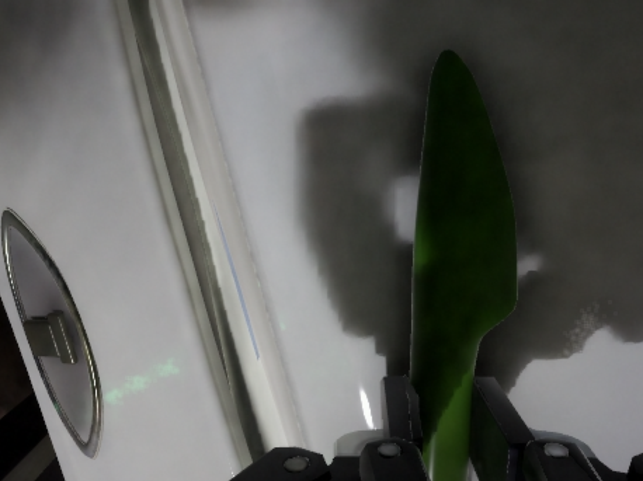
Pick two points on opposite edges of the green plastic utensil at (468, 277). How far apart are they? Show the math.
True size: about 2.5 cm
Edges: (412, 276), (517, 278)
Size in the image = sqrt((517 - 412)^2 + (278 - 276)^2) = 105 px
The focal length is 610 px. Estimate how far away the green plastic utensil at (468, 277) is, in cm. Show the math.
Depth = focal length * true size / size in the image = 610 * 2.5 / 105 = 14.5 cm
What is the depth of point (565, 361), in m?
0.170
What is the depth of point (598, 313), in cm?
16.7
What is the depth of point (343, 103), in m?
0.158
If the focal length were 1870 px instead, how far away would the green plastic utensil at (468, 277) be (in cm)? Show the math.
Depth = focal length * true size / size in the image = 1870 * 2.5 / 105 = 44.5 cm
